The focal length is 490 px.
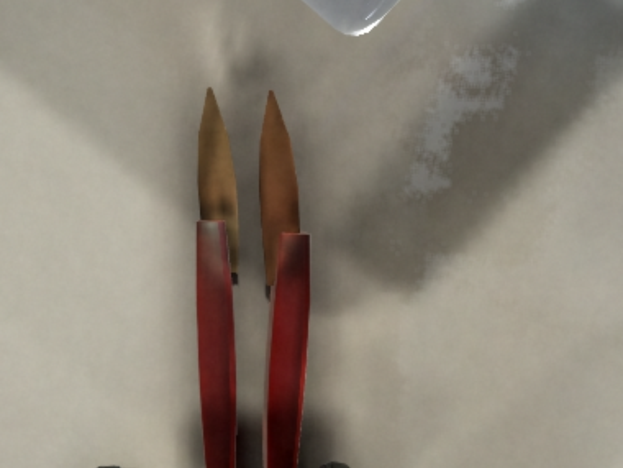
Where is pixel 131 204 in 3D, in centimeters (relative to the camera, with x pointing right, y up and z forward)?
(-4.0, 0.6, 10.1)

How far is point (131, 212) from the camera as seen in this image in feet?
0.33

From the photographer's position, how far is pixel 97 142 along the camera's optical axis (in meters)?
0.10

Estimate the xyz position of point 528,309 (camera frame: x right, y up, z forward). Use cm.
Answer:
(4.5, -1.8, 11.7)

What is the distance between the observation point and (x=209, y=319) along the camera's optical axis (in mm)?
93

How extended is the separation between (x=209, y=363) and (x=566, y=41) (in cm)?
9.8

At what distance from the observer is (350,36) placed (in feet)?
0.35

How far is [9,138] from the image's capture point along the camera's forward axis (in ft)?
0.32

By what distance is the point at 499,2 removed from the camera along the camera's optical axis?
0.370ft

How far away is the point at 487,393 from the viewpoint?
0.12m

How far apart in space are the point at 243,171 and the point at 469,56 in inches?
2.03

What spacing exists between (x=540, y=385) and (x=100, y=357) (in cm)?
9.9

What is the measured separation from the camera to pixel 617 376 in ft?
0.40

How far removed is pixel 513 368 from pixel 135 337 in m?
0.09

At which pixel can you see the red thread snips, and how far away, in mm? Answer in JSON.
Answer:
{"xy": [281, 335], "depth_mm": 96}
